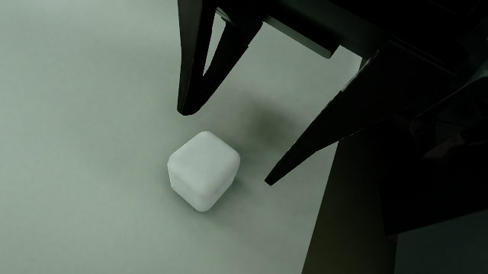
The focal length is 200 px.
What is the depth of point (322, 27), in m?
0.097
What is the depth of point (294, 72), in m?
0.248
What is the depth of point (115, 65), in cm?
18.8
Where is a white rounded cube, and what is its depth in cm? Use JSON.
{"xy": [197, 181], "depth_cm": 9.9}
